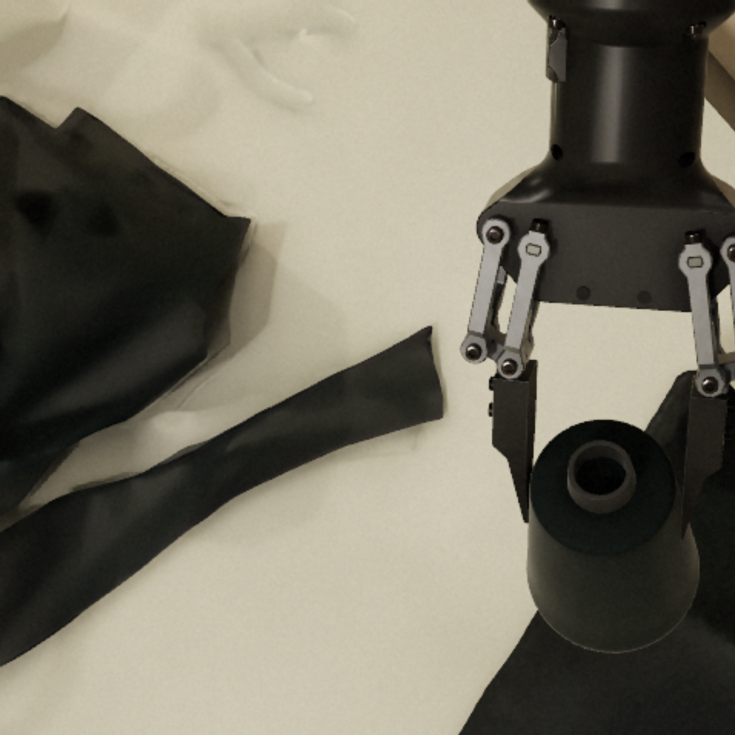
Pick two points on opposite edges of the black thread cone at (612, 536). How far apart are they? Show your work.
Actual span ~ 6.3 cm
Endpoints: (527, 536), (693, 536)
Apparent span = 693 - 527 = 166 px
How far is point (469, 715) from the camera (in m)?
0.705
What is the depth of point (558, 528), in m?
0.502
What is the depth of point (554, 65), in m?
0.454
